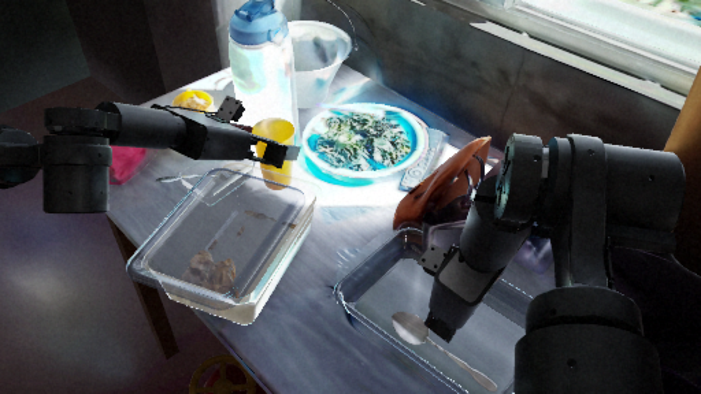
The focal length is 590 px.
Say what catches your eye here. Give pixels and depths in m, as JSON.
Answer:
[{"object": "clear plastic container", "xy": [219, 256], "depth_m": 0.837}, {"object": "small brown bag", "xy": [438, 193], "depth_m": 0.878}]

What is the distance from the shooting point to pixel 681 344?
74.4 centimetres

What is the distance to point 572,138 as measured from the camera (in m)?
0.37

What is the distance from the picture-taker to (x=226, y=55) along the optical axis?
153.4cm

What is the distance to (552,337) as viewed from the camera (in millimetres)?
292

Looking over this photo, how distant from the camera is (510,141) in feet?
1.28

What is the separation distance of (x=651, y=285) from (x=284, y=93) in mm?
654

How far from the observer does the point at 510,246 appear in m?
0.44

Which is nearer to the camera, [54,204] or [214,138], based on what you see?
[54,204]

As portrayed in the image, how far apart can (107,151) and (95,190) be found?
42 mm

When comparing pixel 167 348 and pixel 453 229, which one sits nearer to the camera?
pixel 453 229

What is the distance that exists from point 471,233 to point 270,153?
0.43 metres

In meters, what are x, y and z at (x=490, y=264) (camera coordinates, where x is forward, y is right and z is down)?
(0.474, 0.113, 0.055)

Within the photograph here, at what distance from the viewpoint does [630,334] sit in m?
0.29

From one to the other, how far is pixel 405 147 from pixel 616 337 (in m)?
0.86

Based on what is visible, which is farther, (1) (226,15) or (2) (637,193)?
(1) (226,15)

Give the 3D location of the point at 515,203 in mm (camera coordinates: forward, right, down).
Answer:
(367, 103, 4)

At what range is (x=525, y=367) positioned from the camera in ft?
0.98
